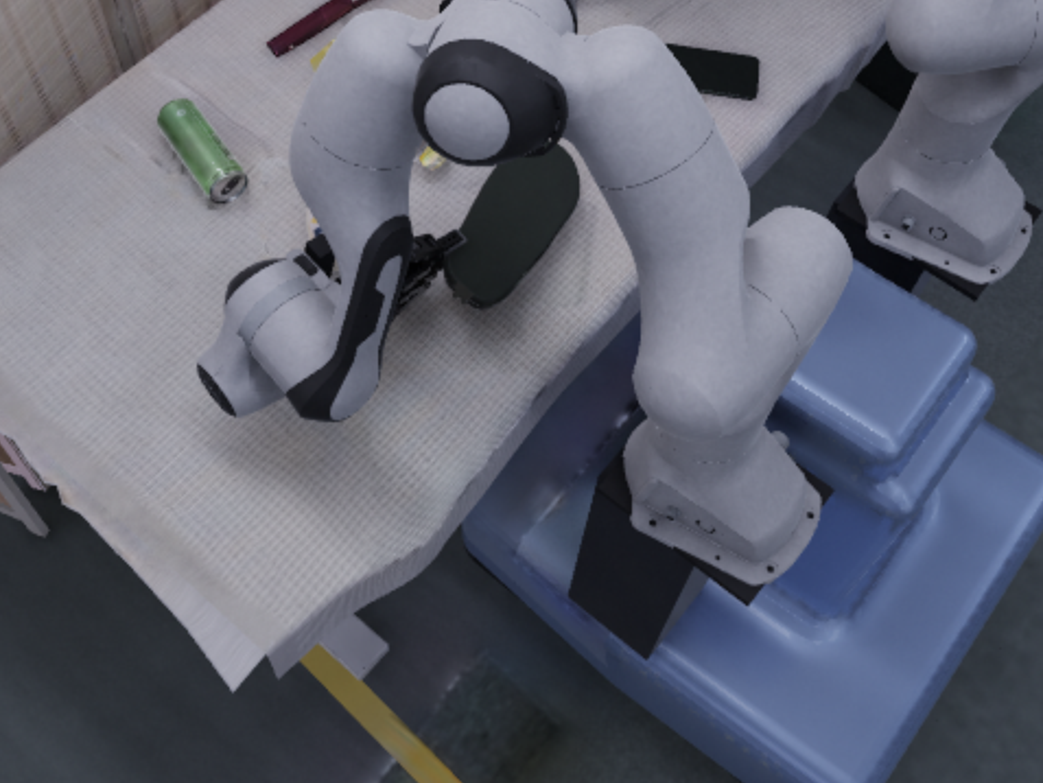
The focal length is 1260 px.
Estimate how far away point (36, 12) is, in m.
1.642
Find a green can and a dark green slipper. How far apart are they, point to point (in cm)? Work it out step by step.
Green can: at (226, 189), depth ≈ 158.0 cm
Dark green slipper: at (499, 237), depth ≈ 149.3 cm
Offset in the image plane ≈ 34.7 cm
Depth offset = 158.0 − 149.3 = 8.7 cm
Straight-line distance = √(offset in the image plane² + depth offset²) = √(34.7² + 8.7²) = 35.8 cm
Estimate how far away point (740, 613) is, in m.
1.784
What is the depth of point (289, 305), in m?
1.238
